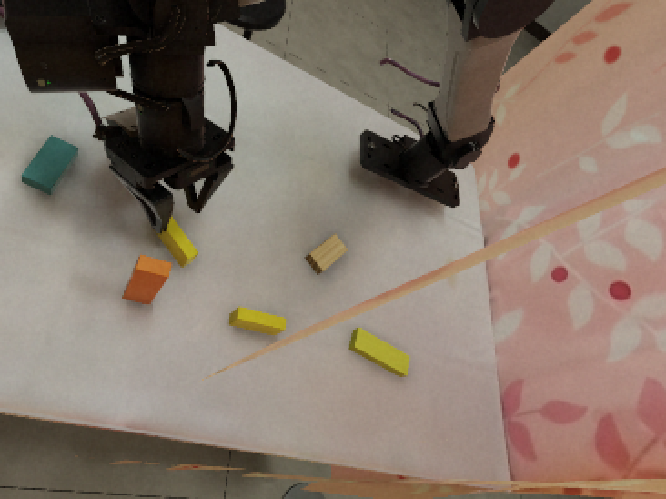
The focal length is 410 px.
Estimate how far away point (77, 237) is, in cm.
43.0
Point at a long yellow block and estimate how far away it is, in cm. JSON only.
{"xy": [368, 350], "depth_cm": 53.5}
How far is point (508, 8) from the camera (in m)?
0.312
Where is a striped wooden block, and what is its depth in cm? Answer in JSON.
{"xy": [317, 257], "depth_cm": 55.1}
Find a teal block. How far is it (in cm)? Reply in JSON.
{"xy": [37, 175], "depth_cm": 41.9}
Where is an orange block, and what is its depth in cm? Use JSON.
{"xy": [148, 283], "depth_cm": 38.3}
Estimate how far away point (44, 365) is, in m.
0.375
